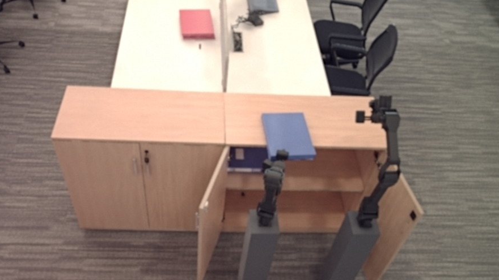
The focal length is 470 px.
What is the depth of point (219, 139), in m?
2.46
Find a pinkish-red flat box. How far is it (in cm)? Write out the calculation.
Position in the image: (198, 23)
Opposite edges: (180, 22), (212, 21)
Size in pixels = sqrt((212 - 180)**2 + (22 - 21)**2) = 32 px
True size ~ 22.5 cm
Depth = focal length * true size / size in pixels = 470 * 22.5 / 32 = 330.5 cm
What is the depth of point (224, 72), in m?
2.73
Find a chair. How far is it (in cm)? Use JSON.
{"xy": [375, 59], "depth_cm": 345.4}
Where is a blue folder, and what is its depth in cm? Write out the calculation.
Position in the image: (279, 129)
Opposite edges: (264, 137), (310, 135)
Size in pixels = sqrt((310 - 264)**2 + (137 - 135)**2) = 46 px
True size ~ 24.2 cm
Depth = focal length * true size / size in pixels = 470 * 24.2 / 46 = 247.3 cm
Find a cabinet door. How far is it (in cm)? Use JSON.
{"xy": [211, 222], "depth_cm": 255.5}
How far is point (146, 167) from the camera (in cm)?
257.7
